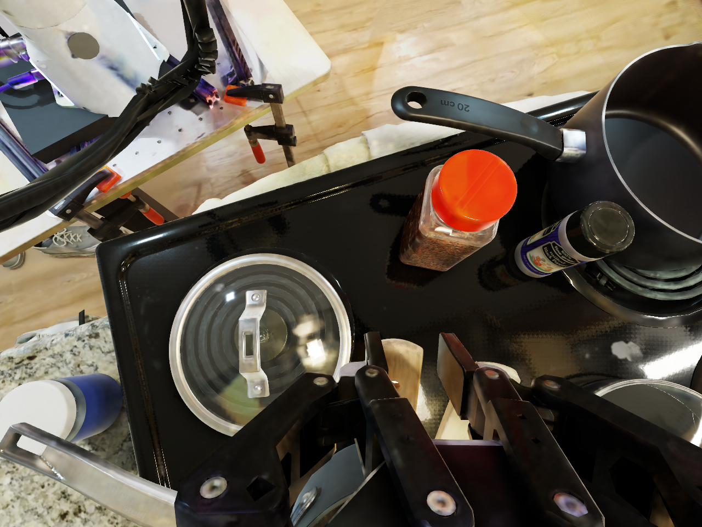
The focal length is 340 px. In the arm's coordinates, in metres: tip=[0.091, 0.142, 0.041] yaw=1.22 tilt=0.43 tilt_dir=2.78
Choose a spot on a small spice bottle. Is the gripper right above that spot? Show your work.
Small spice bottle: at (547, 260)
Spot straight below the gripper: (404, 351)
Offset right in the picture ~ 0.165 m
Offset up in the picture ~ 0.083 m
Picture right, in the arm's axes = (cos(yaw), sin(yaw)) = (cos(1.22), sin(1.22)) = (0.344, 0.939)
Picture up, in the arm's axes = (-sin(yaw), cos(yaw)) = (-0.939, 0.344)
Move = offset right * picture right + offset up * picture up = 0.165 * (0.344, 0.939) + 0.083 * (-0.939, 0.344) = (-0.021, 0.183) m
New position = tip + move = (0.091, 0.142) + (-0.021, 0.183) = (0.070, 0.325) m
Length of the move = sqrt((-0.021)**2 + 0.183**2) = 0.184 m
Lined up (within 0.02 m)? 0.184 >= 0.02, so no
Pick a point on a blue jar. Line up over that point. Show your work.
Blue jar: at (106, 404)
Spot straight below the gripper: (404, 351)
Offset right in the picture ~ -0.276 m
Offset up in the picture ~ -0.063 m
Picture right, in the arm's axes = (cos(yaw), sin(yaw)) = (cos(1.22), sin(1.22)) = (0.344, 0.939)
Picture up, in the arm's axes = (-sin(yaw), cos(yaw)) = (-0.939, 0.344)
Move = offset right * picture right + offset up * picture up = -0.276 * (0.344, 0.939) + (-0.063) * (-0.939, 0.344) = (-0.036, -0.281) m
New position = tip + move = (0.091, 0.142) + (-0.036, -0.281) = (0.055, -0.139) m
Length of the move = sqrt((-0.036)**2 + (-0.281)**2) = 0.283 m
Already lined up (within 0.02 m)? 0.283 >= 0.02, so no
